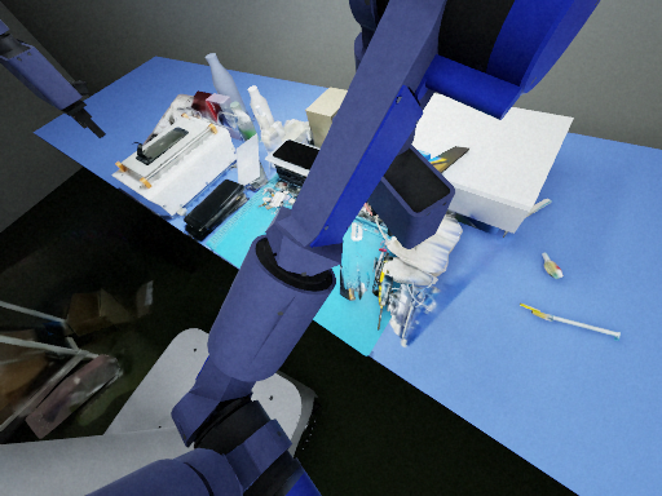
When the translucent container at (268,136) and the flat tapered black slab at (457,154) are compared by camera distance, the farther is the translucent container.
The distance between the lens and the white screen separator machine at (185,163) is 24.6 inches.
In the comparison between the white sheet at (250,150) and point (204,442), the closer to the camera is point (204,442).
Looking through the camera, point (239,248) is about 22.6 inches away.
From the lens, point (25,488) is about 15.1 inches away.
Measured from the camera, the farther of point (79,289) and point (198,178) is point (79,289).
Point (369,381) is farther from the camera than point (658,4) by 19.6 inches.
